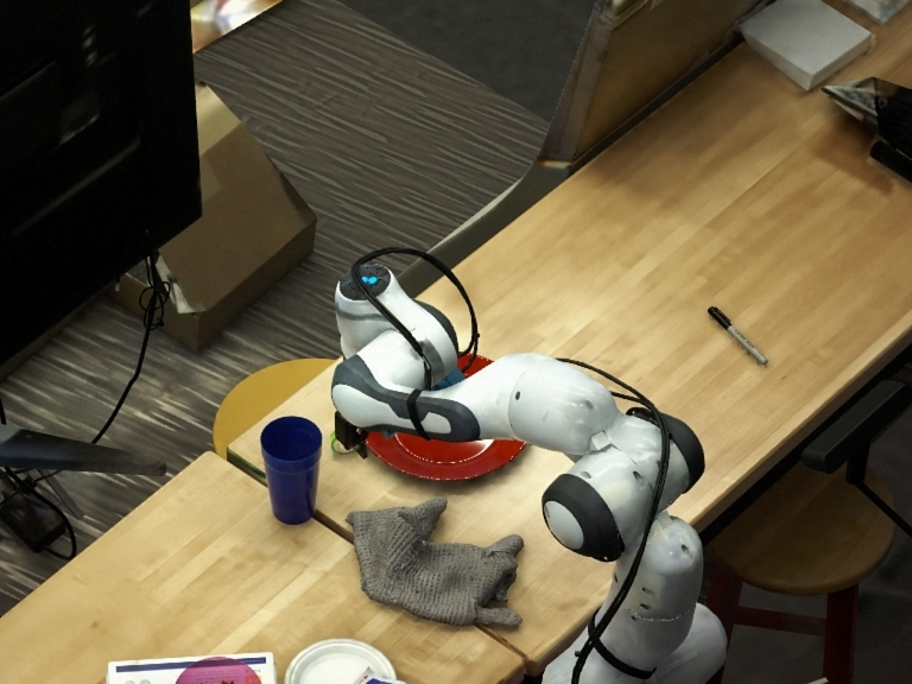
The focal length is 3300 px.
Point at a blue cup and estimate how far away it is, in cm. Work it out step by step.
Location: (303, 442)
Edges: (290, 415), (290, 524)
Apparent size = 524 - 415 = 109 px
True size: about 16.3 cm
Depth = focal length * true size / apparent size = 3300 * 16.3 / 109 = 493.5 cm
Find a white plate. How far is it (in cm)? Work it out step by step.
Location: (330, 654)
Edges: (292, 660), (389, 660)
Apparent size = 389 - 292 = 97 px
True size: about 13.3 cm
Depth = focal length * true size / apparent size = 3300 * 13.3 / 97 = 452.5 cm
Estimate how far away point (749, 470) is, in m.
4.79
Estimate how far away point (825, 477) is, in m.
5.19
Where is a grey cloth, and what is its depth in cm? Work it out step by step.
Location: (400, 533)
Edges: (357, 558), (517, 563)
Apparent size = sqrt((517 - 357)^2 + (563 - 558)^2) = 160 px
True size: about 22.5 cm
Depth = focal length * true size / apparent size = 3300 * 22.5 / 160 = 464.1 cm
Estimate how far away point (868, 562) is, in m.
5.07
